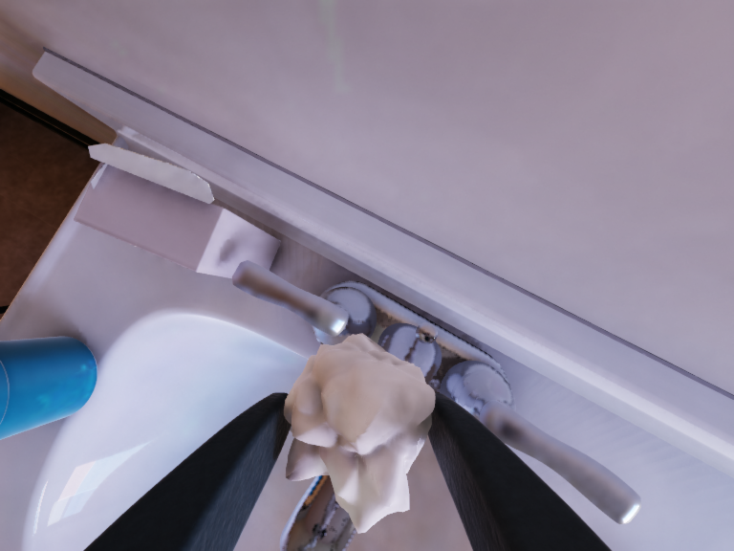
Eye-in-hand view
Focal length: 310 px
The estimated depth of the spot at (50, 386) from the camera is 0.21 metres.
Measured in 3D, the distance from the cardboard box at pixel (121, 207) to the spot at (50, 386) is 0.15 metres.
The depth of the cardboard box at pixel (121, 207) is 0.17 metres.
The spot at (97, 63) and the spot at (445, 391) sit about 0.29 metres from each other.
Measured from the camera, the spot at (97, 63) is 0.18 metres away.
From the lens, the spot at (445, 391) is about 0.20 metres away.
